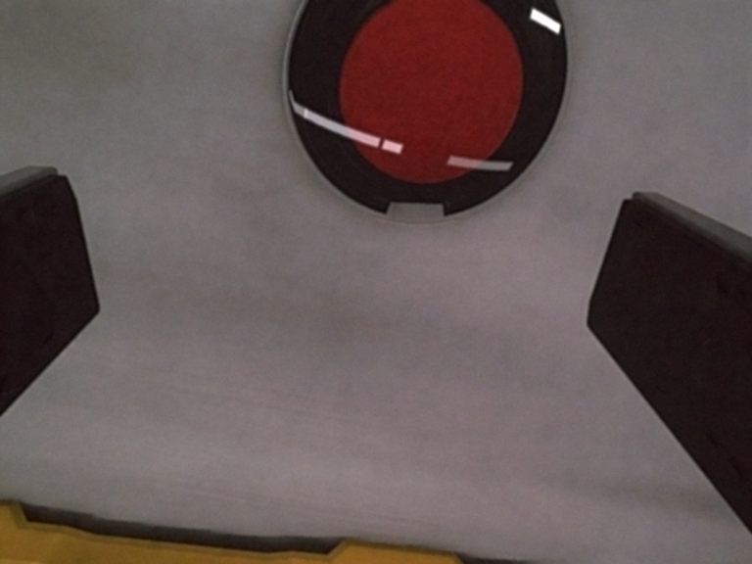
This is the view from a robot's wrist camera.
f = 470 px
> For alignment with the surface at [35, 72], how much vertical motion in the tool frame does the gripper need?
2.5 centimeters up
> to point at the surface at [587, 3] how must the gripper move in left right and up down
5.0 centimeters to the right, then 3.9 centimeters up
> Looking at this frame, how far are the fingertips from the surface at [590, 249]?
roughly 8.3 centimeters
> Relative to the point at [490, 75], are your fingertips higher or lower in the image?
lower
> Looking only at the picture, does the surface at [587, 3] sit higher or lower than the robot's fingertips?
higher
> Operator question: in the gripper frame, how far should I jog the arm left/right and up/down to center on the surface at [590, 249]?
6.5 centimeters to the right, then 2.0 centimeters down
